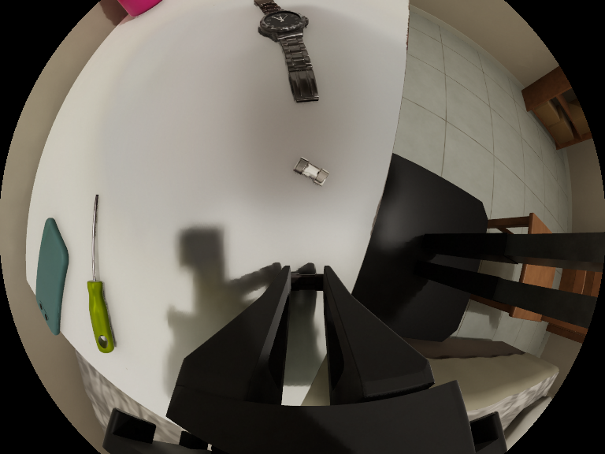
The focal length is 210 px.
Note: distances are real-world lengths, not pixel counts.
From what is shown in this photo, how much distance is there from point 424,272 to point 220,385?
0.67m

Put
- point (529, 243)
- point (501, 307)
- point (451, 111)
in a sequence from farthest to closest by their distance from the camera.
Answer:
1. point (451, 111)
2. point (501, 307)
3. point (529, 243)

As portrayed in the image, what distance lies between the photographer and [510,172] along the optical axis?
3.013 ft

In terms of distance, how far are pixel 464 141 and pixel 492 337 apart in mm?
1333

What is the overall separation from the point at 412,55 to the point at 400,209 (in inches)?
46.85

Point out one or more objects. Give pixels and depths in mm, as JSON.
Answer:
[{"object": "green handled screwdriver", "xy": [95, 305], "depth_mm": 106}, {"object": "teal phone case", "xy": [66, 252], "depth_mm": 117}]

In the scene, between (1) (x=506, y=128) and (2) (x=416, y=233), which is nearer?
(2) (x=416, y=233)

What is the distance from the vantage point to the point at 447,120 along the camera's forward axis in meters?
0.91

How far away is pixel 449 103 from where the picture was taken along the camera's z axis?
0.92 meters

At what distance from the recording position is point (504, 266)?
35.21 inches

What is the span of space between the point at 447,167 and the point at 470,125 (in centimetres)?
44.1

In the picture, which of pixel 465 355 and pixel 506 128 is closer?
pixel 465 355

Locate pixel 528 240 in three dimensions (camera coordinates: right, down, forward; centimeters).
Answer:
(42.7, 2.5, 22.7)

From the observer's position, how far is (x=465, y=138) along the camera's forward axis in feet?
2.99

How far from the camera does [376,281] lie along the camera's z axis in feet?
2.06

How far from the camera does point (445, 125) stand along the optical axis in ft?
2.98

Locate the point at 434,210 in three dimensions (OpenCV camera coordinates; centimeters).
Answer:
(46.9, -5.7, 64.1)

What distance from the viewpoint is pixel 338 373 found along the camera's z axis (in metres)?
0.08
